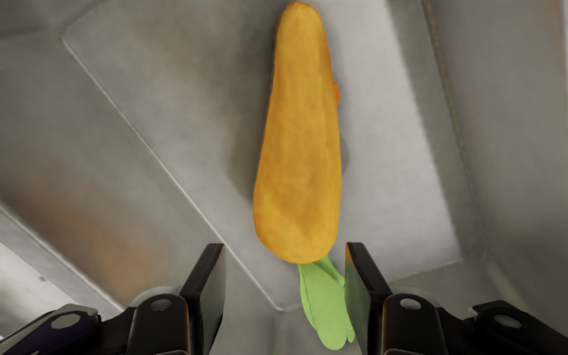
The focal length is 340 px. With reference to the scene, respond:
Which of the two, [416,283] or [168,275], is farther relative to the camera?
[416,283]

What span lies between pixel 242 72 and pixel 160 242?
3.43 inches

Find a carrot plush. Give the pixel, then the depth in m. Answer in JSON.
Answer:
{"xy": [313, 193], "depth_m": 0.139}

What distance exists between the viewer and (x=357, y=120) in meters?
0.159

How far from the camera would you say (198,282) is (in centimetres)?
9.4

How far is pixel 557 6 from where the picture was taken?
73 millimetres

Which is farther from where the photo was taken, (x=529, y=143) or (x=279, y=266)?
(x=279, y=266)

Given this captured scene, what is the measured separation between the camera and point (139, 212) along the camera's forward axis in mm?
155

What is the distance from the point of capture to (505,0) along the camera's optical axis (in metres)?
0.088

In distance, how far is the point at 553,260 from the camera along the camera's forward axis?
0.415 feet

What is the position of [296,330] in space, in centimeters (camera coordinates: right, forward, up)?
(0.8, 22.5, -10.1)

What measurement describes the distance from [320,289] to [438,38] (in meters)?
0.126

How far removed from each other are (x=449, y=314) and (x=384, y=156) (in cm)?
9.7

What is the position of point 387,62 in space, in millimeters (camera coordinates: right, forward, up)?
(44, 144, 49)

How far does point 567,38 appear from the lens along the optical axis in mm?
75

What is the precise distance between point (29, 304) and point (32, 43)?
0.100 metres

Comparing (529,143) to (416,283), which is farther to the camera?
(416,283)

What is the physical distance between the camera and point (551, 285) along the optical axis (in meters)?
0.138
